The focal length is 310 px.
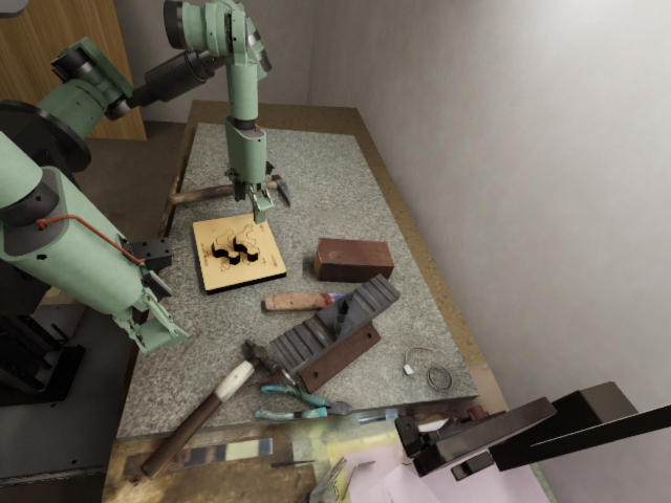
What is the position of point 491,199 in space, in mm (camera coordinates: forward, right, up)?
(623, 315, 105)

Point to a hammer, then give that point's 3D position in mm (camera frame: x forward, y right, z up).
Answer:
(206,192), at (791, -333, 152)

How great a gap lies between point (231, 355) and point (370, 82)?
1.179m

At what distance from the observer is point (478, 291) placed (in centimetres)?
66.7

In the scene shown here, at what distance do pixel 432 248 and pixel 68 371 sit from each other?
1.178 metres

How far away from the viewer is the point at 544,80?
50.0cm

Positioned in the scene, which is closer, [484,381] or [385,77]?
[484,381]

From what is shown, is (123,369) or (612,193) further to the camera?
(123,369)

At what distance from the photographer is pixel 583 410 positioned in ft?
1.222

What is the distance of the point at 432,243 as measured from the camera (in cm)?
84.0

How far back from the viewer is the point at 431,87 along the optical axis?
2.703ft

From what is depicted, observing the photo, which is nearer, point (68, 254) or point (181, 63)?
point (68, 254)

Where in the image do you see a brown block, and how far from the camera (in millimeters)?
[336,253], 661 millimeters

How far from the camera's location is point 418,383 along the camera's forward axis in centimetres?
56.6

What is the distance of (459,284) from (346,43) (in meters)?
1.444

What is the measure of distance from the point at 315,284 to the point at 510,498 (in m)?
0.493

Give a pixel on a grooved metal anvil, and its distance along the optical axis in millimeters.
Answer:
(307,350), 460 millimeters

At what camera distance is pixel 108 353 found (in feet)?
3.405

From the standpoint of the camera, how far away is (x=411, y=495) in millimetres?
466

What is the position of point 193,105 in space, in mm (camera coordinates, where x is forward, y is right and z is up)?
(1208, -557, 574)
